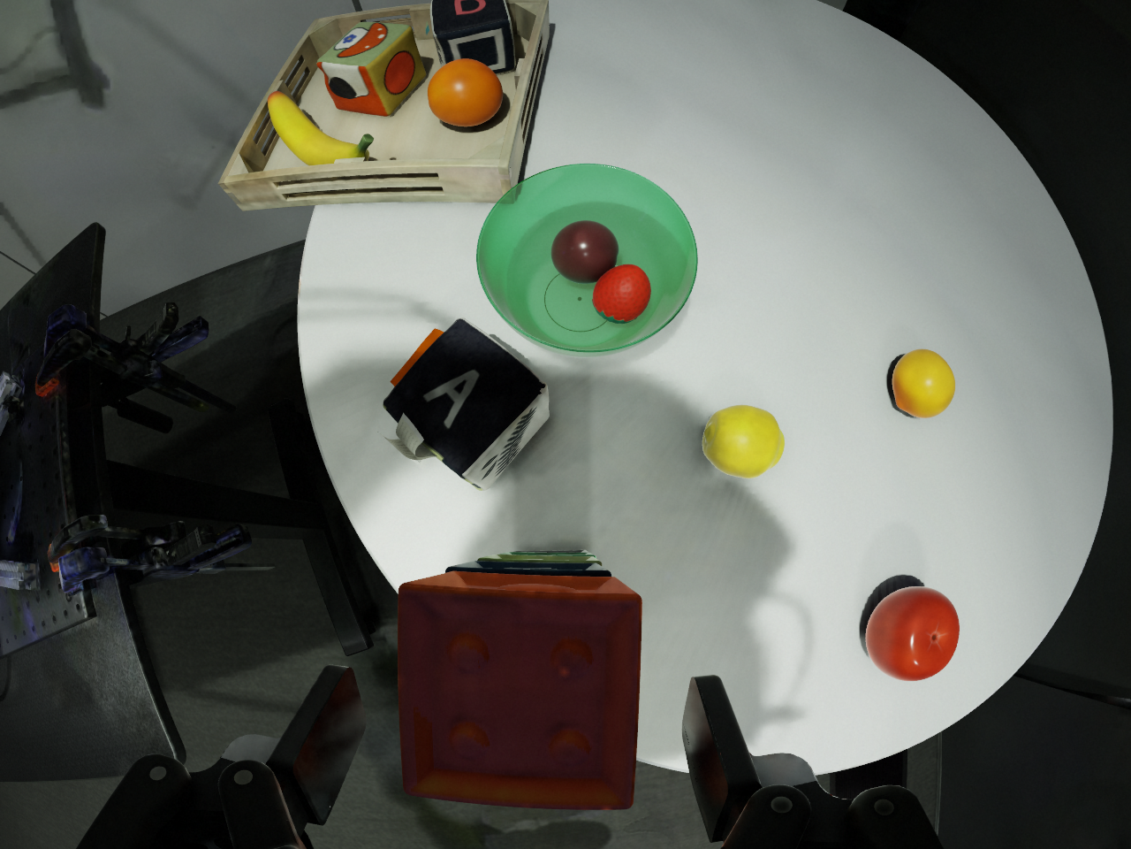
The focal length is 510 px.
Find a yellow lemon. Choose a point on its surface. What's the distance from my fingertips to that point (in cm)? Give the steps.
Where the fingertips would meet: pixel (522, 678), depth ~ 12.3 cm
Yellow lemon: pixel (736, 447), depth ~ 33.5 cm
Ahead = object depth - fingertip depth = 33.5 - 12.3 = 21.2 cm
Right of the fingertips ~ 12.8 cm
Down from the fingertips ~ -5.1 cm
Distance = sqrt(ahead**2 + right**2 + down**2) = sqrt(21.2**2 + 12.8**2 + (-5.1)**2) = 25.3 cm
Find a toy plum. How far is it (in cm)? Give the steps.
Pixel: (573, 254)
Edge pixels: (558, 273), (609, 229)
Size in pixels = sqrt((609 - 558)**2 + (273 - 229)**2) = 67 px
True size ~ 5.2 cm
Distance = focal length * true size / size in pixels = 510 * 5.2 / 67 = 39.6 cm
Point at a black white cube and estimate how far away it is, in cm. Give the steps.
Pixel: (450, 404)
Edge pixels: (416, 464), (509, 351)
Size in pixels = sqrt((509 - 416)**2 + (464 - 351)**2) = 146 px
True size ~ 9.4 cm
Distance = focal length * true size / size in pixels = 510 * 9.4 / 146 = 32.8 cm
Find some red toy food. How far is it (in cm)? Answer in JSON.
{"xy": [899, 649], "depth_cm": 28.8}
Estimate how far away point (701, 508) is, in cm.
37.5
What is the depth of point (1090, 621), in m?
0.530
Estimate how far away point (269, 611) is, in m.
1.058
